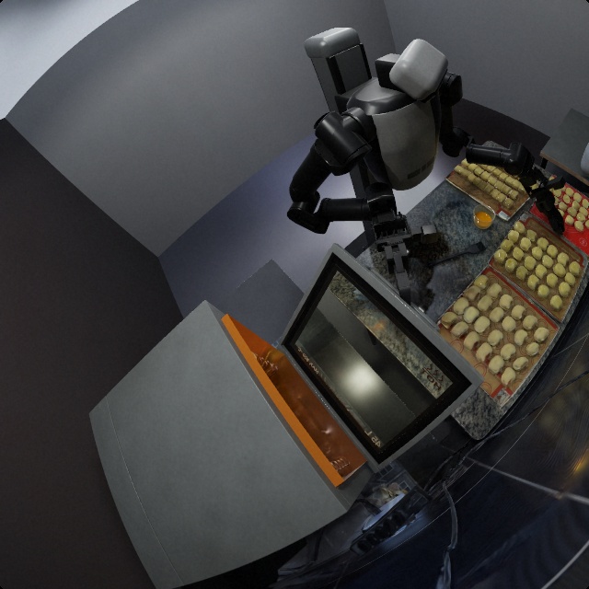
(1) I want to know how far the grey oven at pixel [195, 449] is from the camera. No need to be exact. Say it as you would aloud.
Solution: forty-five centimetres
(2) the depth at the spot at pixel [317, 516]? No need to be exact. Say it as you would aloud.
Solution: thirty-four centimetres
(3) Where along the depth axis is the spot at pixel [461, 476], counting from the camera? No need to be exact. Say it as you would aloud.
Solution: fifty-eight centimetres
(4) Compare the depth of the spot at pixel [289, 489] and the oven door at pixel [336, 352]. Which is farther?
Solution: the oven door at pixel [336, 352]
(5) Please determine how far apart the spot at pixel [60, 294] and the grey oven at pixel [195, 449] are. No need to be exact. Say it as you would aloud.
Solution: one hundred nine centimetres
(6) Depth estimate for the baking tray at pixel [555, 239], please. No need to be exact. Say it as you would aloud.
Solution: seventy-eight centimetres
